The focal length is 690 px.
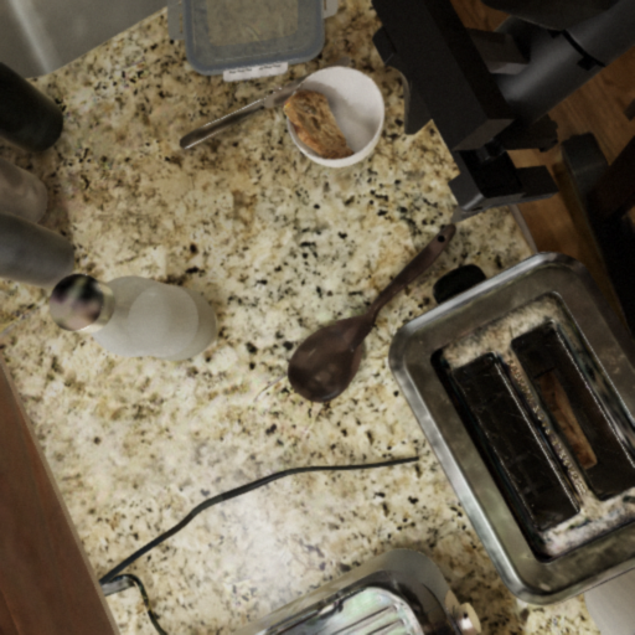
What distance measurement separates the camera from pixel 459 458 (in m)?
0.55

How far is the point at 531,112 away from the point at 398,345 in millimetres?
236

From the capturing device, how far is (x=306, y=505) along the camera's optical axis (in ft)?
2.51

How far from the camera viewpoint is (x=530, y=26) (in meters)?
0.36

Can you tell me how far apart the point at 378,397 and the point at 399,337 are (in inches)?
7.97

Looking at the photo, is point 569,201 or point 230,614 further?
point 569,201

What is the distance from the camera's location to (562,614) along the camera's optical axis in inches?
28.10

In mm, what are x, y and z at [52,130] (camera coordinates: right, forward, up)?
(-321, 832, 227)

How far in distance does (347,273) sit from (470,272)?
192 millimetres

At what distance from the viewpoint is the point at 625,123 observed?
164.3 cm

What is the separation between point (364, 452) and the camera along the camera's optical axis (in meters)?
0.76

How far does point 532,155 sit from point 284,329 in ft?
3.68

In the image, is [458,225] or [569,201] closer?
[458,225]

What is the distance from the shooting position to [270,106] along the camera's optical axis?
812 mm

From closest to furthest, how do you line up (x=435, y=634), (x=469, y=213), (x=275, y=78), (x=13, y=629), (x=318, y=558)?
(x=13, y=629) < (x=469, y=213) < (x=435, y=634) < (x=318, y=558) < (x=275, y=78)

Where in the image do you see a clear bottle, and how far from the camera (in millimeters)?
[144, 318], 597 millimeters

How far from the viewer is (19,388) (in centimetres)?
83.1

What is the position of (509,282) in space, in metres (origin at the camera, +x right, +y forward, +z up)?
(0.157, 0.561, 0.029)

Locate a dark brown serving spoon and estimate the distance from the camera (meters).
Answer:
[337, 347], 0.774 meters
